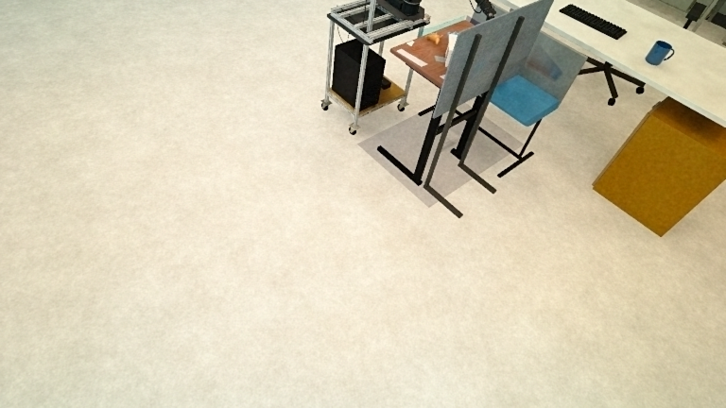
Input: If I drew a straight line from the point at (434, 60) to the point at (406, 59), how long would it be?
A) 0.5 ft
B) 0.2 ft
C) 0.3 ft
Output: A)
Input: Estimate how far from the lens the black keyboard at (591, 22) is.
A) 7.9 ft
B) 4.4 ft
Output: A)
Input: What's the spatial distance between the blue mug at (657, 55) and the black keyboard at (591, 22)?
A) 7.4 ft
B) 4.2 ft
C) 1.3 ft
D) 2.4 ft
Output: C)
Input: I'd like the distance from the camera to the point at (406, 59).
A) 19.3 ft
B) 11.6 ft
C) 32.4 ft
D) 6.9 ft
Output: D)
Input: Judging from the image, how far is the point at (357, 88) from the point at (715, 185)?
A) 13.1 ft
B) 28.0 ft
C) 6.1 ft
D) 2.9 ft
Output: C)
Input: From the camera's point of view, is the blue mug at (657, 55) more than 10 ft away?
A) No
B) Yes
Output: A)
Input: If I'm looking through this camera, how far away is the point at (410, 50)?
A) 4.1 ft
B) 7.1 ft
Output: B)
